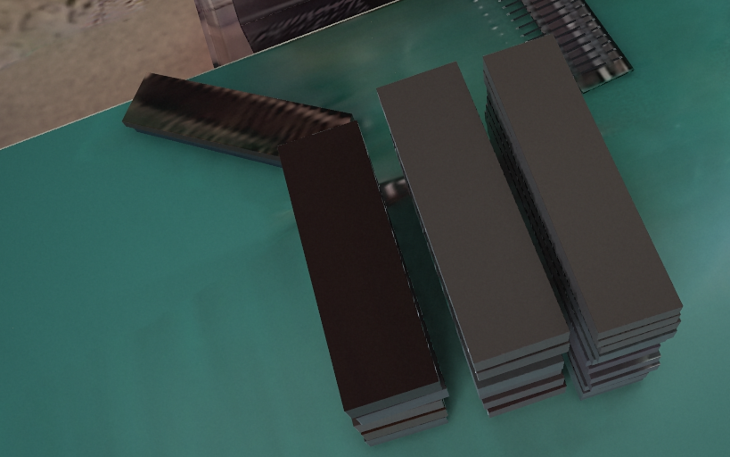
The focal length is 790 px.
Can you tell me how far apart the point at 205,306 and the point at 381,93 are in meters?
0.33

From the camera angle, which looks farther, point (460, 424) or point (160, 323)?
point (160, 323)

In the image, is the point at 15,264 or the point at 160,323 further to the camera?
the point at 15,264

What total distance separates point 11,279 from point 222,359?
28.3 centimetres

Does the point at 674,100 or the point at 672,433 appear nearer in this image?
the point at 672,433

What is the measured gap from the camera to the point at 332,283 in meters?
0.68

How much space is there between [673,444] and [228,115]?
58.6 centimetres

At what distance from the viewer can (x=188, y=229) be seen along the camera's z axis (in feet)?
2.97

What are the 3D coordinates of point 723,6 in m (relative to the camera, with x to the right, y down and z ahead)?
(0.417, -0.257, 0.901)

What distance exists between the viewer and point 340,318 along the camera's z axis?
0.67 m

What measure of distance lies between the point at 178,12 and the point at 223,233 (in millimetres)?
1352

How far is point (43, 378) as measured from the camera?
860mm

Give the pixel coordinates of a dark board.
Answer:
(358,236)

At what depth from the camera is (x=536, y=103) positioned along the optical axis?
0.64m

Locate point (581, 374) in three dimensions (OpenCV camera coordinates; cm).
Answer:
(19.5, 13.2, 70.5)

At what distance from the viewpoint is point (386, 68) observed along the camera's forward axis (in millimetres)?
949

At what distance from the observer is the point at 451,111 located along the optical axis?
0.67 metres

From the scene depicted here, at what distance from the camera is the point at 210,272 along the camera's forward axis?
0.88m
